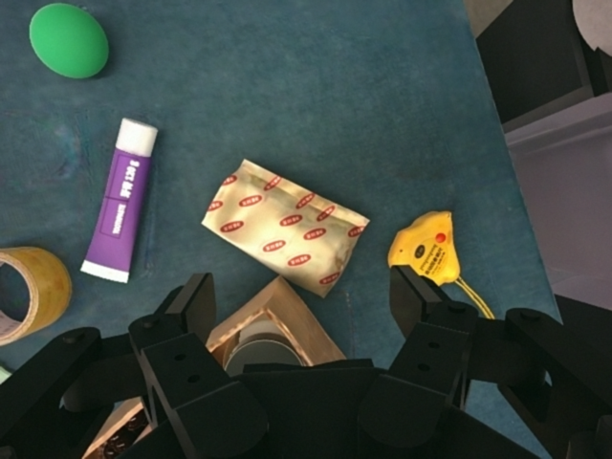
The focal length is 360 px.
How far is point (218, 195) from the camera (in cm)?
35.5
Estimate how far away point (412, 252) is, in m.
0.36
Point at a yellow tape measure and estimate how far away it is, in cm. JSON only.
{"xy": [425, 255], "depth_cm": 36.0}
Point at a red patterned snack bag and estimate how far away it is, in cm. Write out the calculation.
Pixel: (306, 251)
Opposite edges: (218, 192), (348, 260)
Span in pixels = sqrt((348 - 218)^2 + (260 - 192)^2) = 147 px
True span ≈ 14.8 cm
Distance = focal length * true span / span in pixels = 360 * 14.8 / 147 = 36.2 cm
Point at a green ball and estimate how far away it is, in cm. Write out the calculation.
Pixel: (63, 45)
Opposite edges: (45, 64), (92, 17)
Span in pixels = sqrt((92 - 45)^2 + (64 - 17)^2) = 66 px
True span ≈ 6.3 cm
Distance = focal length * true span / span in pixels = 360 * 6.3 / 66 = 34.4 cm
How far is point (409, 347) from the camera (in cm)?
8.0
